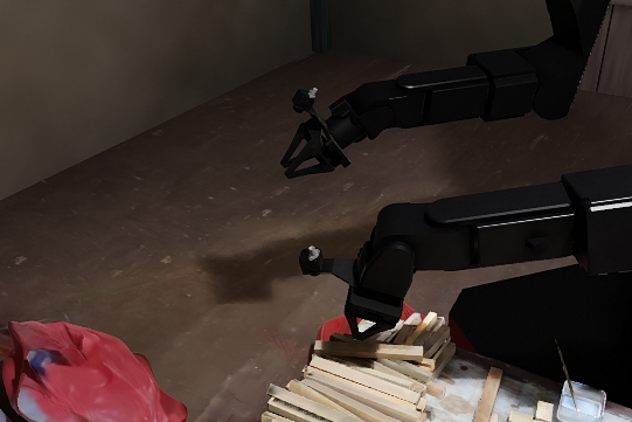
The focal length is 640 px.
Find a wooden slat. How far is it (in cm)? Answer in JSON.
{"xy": [361, 350], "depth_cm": 89.4}
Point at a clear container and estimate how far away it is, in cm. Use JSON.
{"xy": [591, 407], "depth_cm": 88.4}
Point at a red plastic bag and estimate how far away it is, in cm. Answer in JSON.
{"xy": [111, 376], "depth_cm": 128.2}
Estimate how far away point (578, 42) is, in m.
1.017
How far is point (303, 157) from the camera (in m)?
1.039
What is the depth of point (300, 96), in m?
0.988
